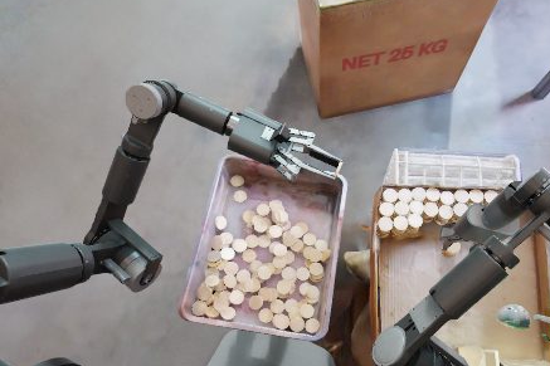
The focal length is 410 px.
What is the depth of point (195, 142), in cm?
179.1
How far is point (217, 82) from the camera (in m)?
1.879
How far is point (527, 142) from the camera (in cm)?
179.1
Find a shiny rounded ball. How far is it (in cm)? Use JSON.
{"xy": [516, 321], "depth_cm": 76.4}
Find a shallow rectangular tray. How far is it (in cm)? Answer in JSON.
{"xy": [321, 213], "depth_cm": 112.6}
